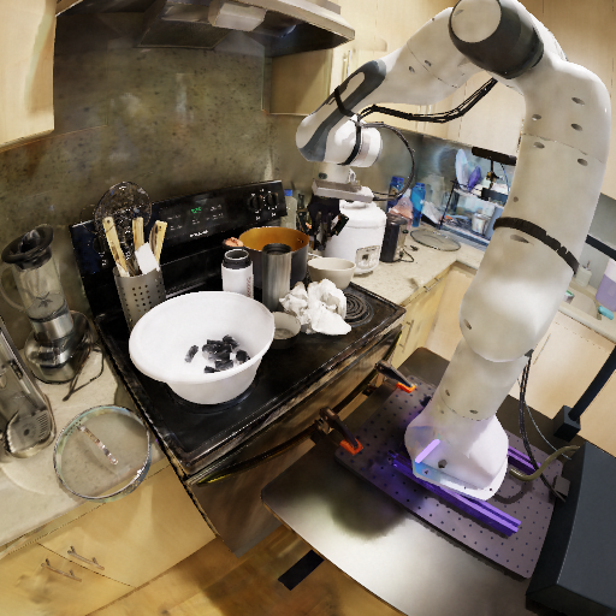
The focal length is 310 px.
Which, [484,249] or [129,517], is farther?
[484,249]

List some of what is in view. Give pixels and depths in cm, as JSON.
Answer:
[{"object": "silver steel tumbler", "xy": [280, 273], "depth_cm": 79.8}, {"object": "crumpled white cloth", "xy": [306, 306], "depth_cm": 83.4}, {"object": "clear glass pot lid", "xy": [105, 454], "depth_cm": 44.9}, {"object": "large white bowl", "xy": [184, 323], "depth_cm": 67.7}]

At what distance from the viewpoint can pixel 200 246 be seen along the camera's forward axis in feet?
3.226

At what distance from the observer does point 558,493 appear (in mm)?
408

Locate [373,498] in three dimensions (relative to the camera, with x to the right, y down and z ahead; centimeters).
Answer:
(11.6, 33.9, 47.9)

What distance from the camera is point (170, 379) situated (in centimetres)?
46.1

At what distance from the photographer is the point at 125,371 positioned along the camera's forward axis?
2.057 ft

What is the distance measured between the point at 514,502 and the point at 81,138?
1331 mm

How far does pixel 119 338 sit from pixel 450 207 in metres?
2.150

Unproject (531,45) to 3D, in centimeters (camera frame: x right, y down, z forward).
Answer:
(22.4, -26.4, 17.7)

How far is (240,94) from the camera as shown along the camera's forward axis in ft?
2.958

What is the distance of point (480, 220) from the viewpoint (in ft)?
5.537

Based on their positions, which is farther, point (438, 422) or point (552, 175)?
point (438, 422)

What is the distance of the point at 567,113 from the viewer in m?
0.192

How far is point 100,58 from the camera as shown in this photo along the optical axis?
52.4 centimetres

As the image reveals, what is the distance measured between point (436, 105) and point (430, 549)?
1794mm

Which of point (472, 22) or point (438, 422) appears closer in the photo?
point (472, 22)

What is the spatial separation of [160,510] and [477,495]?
29.88 inches
